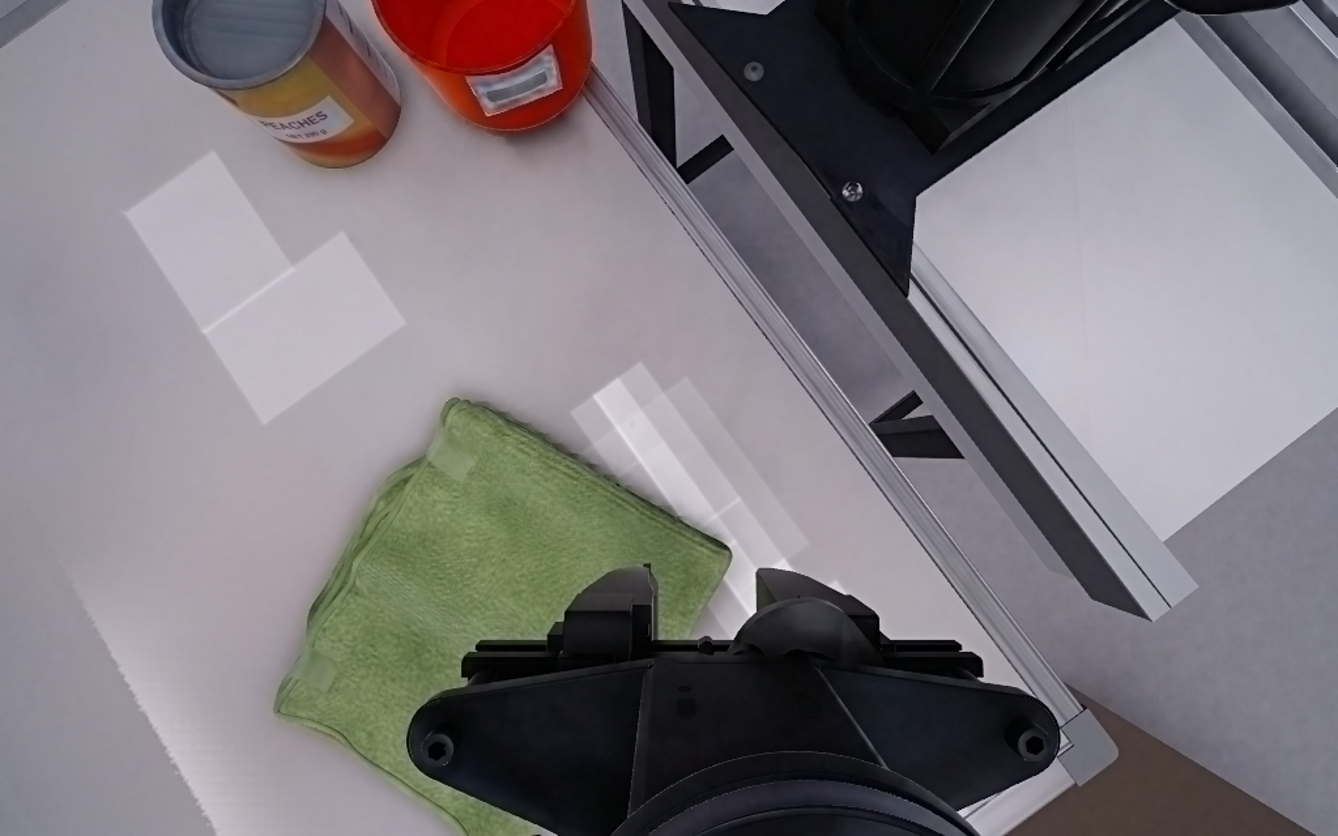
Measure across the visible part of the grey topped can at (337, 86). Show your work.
True span ≈ 6.2 cm
Edge pixels: (270, 135), (380, 56)
Span in the image = sqrt((380 - 270)^2 + (135 - 56)^2) = 135 px
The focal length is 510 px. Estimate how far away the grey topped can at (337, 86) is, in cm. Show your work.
Distance = focal length * true span / span in the image = 510 * 6.2 / 135 = 23.4 cm
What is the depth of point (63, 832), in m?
0.234
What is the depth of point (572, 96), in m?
0.242
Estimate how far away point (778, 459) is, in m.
0.235
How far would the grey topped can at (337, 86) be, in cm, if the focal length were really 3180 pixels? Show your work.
Distance = focal length * true span / span in the image = 3180 * 6.2 / 135 = 146.0 cm
